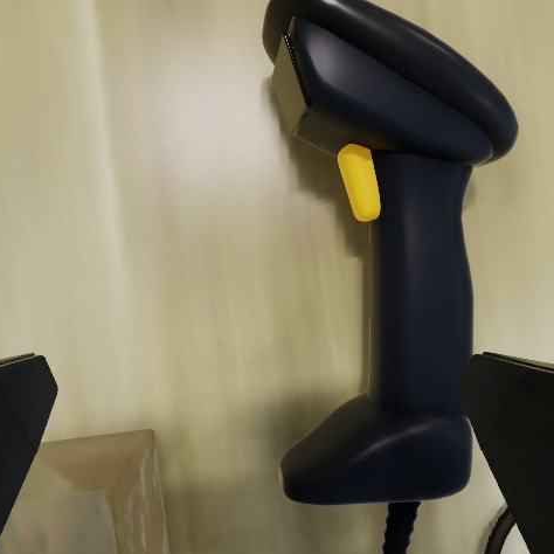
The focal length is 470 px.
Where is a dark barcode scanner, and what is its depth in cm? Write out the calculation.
Location: (430, 109)
Endpoints: (387, 9), (408, 545)
Size in the image = sqrt((408 - 387)^2 + (545 - 9)^2) = 536 px
Real size: about 18.1 cm
Depth = focal length * real size / size in the image = 470 * 18.1 / 536 = 15.9 cm
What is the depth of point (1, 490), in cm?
8.0
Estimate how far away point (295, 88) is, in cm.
15.5
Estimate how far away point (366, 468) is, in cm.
15.4
